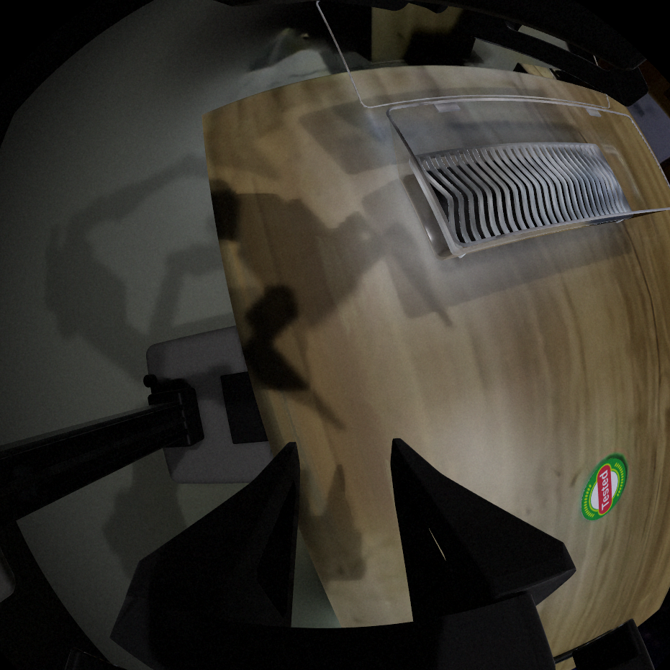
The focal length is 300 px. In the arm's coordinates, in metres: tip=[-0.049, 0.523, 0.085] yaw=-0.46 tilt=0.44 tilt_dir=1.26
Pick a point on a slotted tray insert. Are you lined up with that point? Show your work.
Slotted tray insert: pixel (605, 168)
Spot straight below the gripper: (351, 404)
Gap right in the picture ≈ 0.278 m
Gap up in the picture ≈ 0.221 m
Picture right, in the arm's axes = (cos(yaw), sin(yaw)) = (cos(-0.46), sin(-0.46)) = (0.896, -0.444)
Picture up, in the arm's axes = (-sin(yaw), cos(yaw)) = (0.444, 0.896)
Move = gap right × picture right + gap up × picture up = 0.278 × (0.896, -0.444) + 0.221 × (0.444, 0.896) = (0.347, 0.075) m
New position = tip + move = (-0.049, 0.523) + (0.347, 0.075) = (0.298, 0.598) m
Distance to move = √(0.347² + 0.075²) = 0.355 m
Lined up (within 0.02 m)? 0.355 ≥ 0.02, so no
